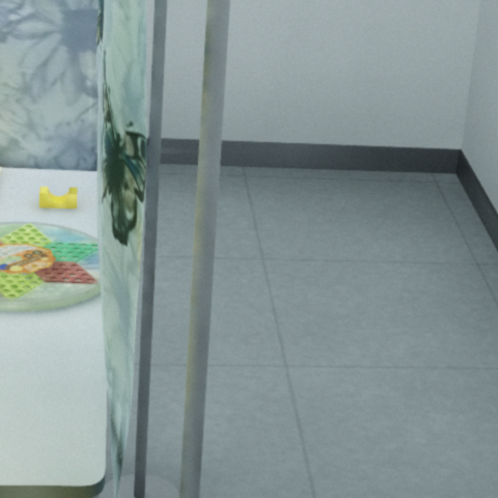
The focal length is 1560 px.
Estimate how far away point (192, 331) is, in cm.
163.1
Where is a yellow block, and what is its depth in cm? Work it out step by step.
Pixel: (46, 201)
Opposite edges: (39, 197), (76, 197)
Apparent span = 76 - 39 = 37 px
Real span ≈ 6.0 cm
Depth = focal length * real span / apparent span = 1560 * 6.0 / 37 = 253.0 cm
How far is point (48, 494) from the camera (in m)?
1.844
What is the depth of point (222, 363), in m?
3.703
